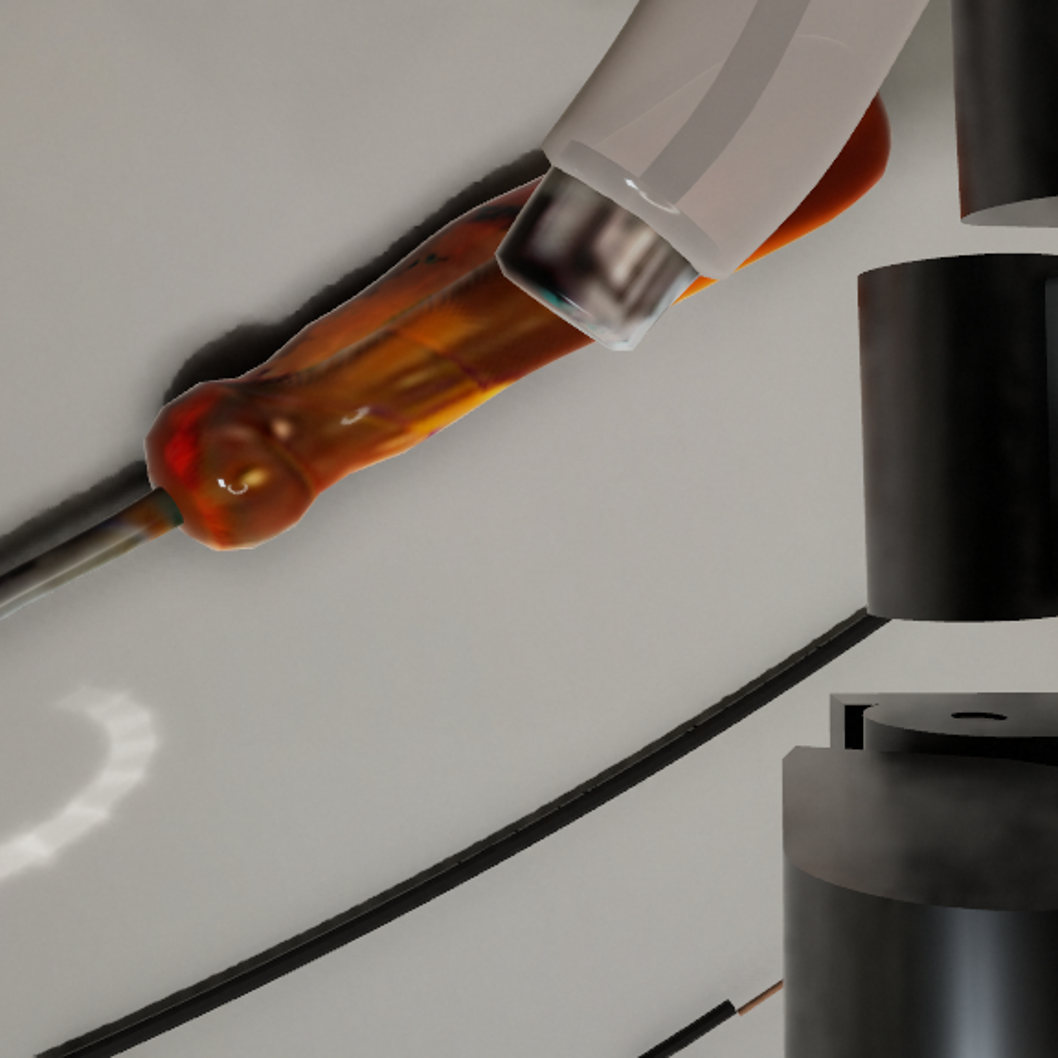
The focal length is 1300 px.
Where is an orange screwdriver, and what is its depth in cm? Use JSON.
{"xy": [219, 458], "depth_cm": 14.7}
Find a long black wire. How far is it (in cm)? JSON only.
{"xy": [539, 829], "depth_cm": 19.2}
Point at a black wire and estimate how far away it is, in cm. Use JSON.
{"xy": [726, 1012], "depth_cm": 21.5}
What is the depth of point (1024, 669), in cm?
22.7
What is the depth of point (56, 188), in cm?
14.9
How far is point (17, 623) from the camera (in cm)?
15.9
